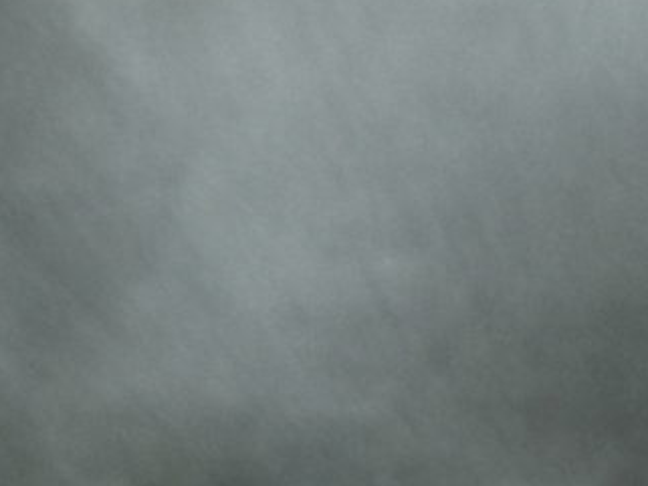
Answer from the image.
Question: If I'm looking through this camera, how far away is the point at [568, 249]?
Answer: The point at [568, 249] is at a depth of 7.5 centimetres.

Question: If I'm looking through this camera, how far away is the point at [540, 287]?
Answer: The point at [540, 287] is at a depth of 7.9 centimetres.

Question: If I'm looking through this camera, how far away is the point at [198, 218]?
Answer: The point at [198, 218] is at a depth of 7.6 centimetres.

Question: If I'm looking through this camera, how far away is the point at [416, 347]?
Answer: The point at [416, 347] is at a depth of 8.5 centimetres.

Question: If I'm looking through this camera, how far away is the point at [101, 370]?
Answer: The point at [101, 370] is at a depth of 8.9 centimetres.

